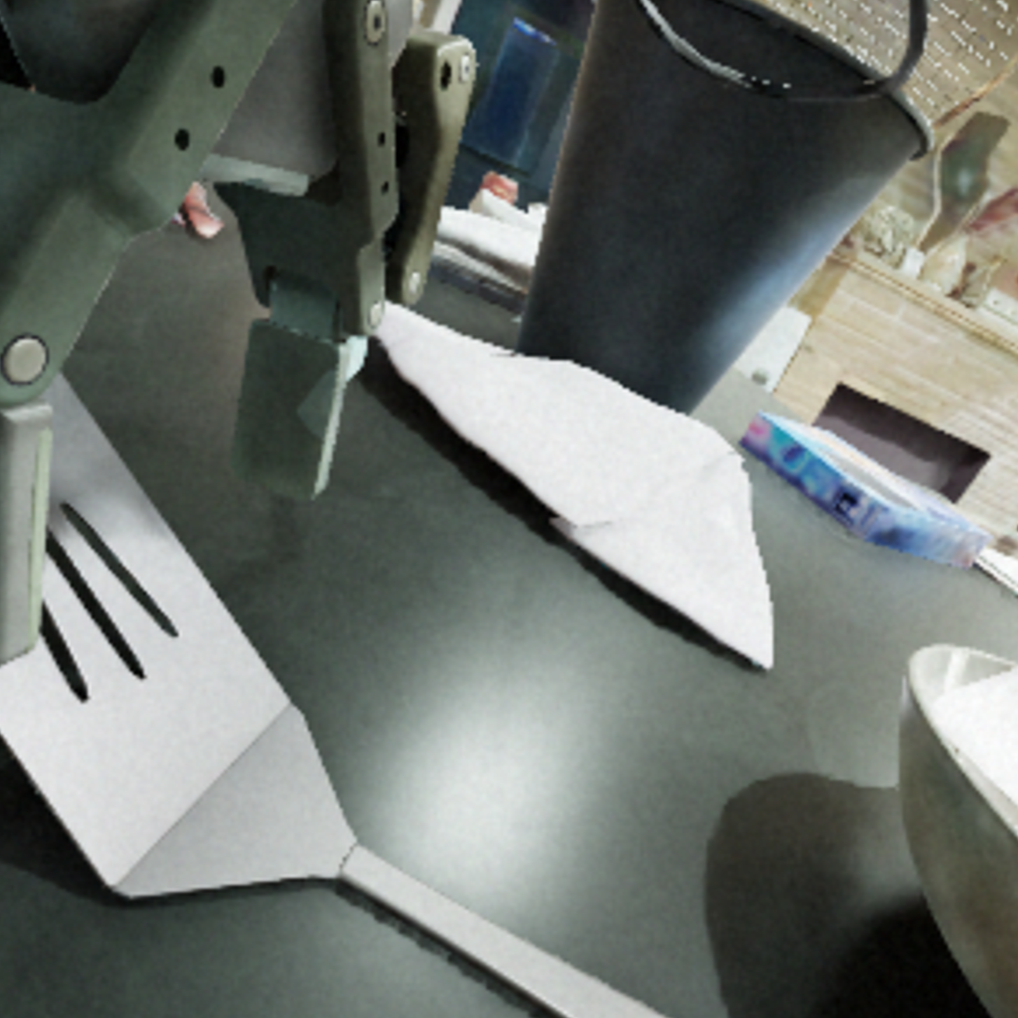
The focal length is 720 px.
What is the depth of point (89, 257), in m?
0.081
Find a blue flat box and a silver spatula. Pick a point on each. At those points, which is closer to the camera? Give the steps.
Blue flat box: at (778, 439), depth ≈ 63.9 cm
Silver spatula: at (211, 739), depth ≈ 14.5 cm
Compare the depths: 14.5 < 63.9
Closer: silver spatula
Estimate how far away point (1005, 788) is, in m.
0.176
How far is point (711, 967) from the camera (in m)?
0.156
